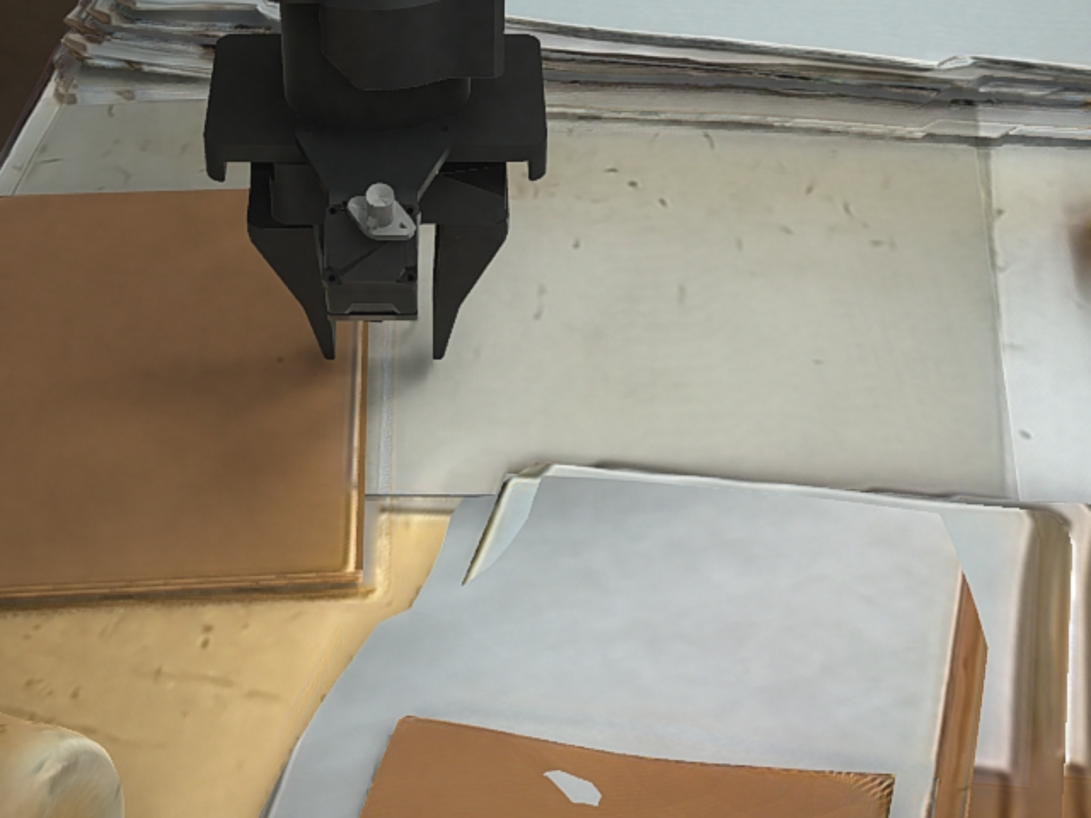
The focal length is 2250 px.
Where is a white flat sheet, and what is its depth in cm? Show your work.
Position in the image: (892, 655)
Edges: (363, 645), (987, 645)
Apparent span = 987 - 363 = 624 px
Actual span ≈ 17.8 cm
Distance from the camera = focal length * actual span / apparent span = 2250 * 17.8 / 624 = 64.2 cm
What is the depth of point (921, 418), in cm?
72.5
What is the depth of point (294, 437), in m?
0.72
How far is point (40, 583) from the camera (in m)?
0.68
